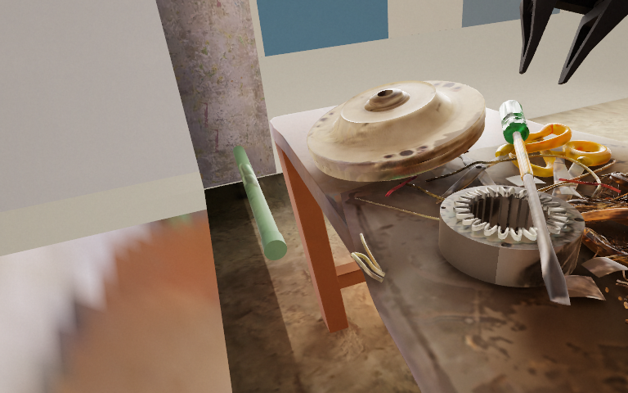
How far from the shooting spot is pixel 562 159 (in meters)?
0.405

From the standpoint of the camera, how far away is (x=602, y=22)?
33.8 centimetres

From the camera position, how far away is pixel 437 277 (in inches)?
10.73

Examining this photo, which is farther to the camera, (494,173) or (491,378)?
(494,173)

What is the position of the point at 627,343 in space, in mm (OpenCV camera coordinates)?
(168, 79, 209)

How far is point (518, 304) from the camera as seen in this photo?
0.242 meters

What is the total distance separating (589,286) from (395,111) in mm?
238

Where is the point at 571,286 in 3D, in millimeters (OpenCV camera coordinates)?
(161, 56, 245)

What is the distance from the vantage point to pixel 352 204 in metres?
0.381

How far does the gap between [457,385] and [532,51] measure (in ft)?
1.035

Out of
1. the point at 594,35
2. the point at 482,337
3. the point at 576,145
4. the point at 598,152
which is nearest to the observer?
the point at 482,337

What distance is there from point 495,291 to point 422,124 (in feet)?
0.643

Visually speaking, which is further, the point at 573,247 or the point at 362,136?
the point at 362,136

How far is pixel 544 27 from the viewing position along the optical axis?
0.354 meters

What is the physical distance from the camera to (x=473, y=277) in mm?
268

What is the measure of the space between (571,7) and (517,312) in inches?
12.74

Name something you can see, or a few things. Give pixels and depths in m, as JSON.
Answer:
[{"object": "green handled screwdriver", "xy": [512, 121], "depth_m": 0.418}, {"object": "film scrap", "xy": [598, 266], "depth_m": 0.252}, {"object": "open yellow handled scissors", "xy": [562, 139], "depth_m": 0.420}, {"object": "slotted stator ring", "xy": [485, 206], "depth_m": 0.306}, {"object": "cream fan motor casing", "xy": [419, 111], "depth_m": 0.397}]

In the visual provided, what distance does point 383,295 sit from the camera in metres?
0.262
